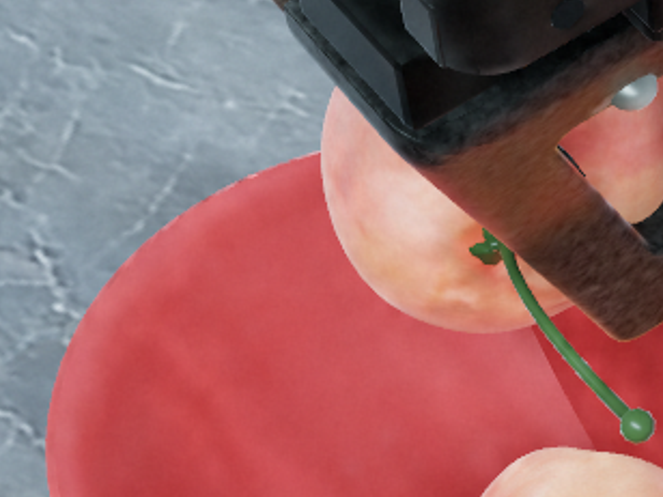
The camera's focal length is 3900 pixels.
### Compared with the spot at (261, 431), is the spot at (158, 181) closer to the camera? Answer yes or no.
No.

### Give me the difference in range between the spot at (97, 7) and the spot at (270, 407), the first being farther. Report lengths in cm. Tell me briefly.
Close to 9.8 cm.

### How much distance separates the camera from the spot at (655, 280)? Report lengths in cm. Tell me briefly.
Roughly 40.4 cm from the viewpoint.

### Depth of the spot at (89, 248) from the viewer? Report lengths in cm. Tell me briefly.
It's about 52.8 cm away.

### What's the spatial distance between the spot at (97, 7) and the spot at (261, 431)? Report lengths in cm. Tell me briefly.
Around 11.7 cm, point to point.

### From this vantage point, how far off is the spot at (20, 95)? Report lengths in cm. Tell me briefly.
It's about 54.8 cm away.

